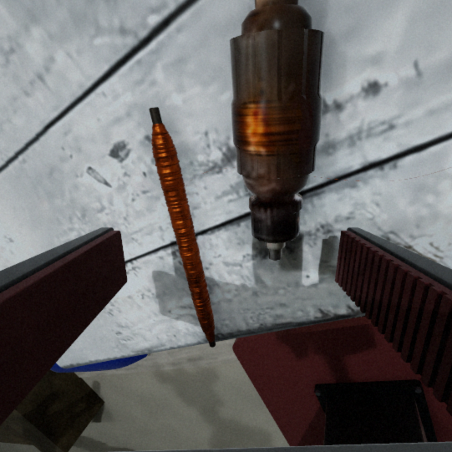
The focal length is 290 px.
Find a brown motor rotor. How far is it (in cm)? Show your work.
Location: (277, 94)
Opposite edges: (231, 102), (322, 102)
Apparent span = 322 - 231 = 91 px
True span ≈ 3.3 cm
Depth = focal length · true span / apparent span = 290 · 3.3 / 91 = 10.5 cm
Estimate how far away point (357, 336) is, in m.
0.494
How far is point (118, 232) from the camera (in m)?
0.106
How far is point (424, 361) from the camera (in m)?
0.065
